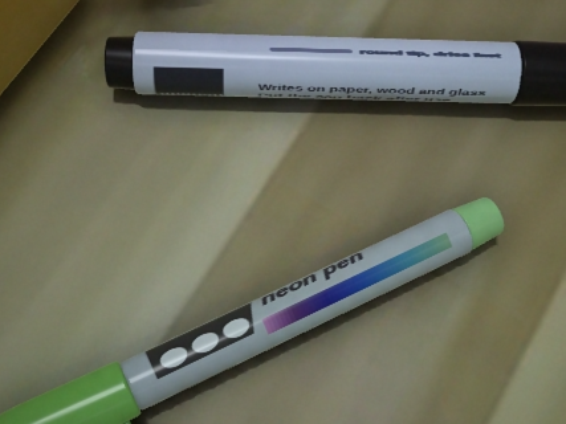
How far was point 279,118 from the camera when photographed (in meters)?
0.225

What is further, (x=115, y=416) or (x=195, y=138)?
(x=195, y=138)

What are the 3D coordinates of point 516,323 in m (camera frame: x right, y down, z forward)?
(0.058, 0.028, 0.208)

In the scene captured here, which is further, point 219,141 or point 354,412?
point 219,141

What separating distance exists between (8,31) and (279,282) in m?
0.091

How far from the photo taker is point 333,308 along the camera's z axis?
0.196 metres

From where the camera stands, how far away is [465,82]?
216 mm

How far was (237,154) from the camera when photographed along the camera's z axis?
22.1 cm

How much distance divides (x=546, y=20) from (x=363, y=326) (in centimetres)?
10.6

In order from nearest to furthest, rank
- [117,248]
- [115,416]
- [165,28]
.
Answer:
[115,416] → [117,248] → [165,28]

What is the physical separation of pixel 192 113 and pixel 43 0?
4.7 centimetres

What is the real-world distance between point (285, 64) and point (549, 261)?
0.084 metres

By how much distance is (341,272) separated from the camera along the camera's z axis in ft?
0.648

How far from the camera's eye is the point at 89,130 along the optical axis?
0.726 feet

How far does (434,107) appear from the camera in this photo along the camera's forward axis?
22.9cm

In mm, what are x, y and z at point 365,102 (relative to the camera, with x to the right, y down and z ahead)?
(22, -30, 228)

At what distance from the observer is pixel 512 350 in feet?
0.675

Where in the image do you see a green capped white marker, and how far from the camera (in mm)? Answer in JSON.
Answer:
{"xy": [163, 359], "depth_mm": 187}
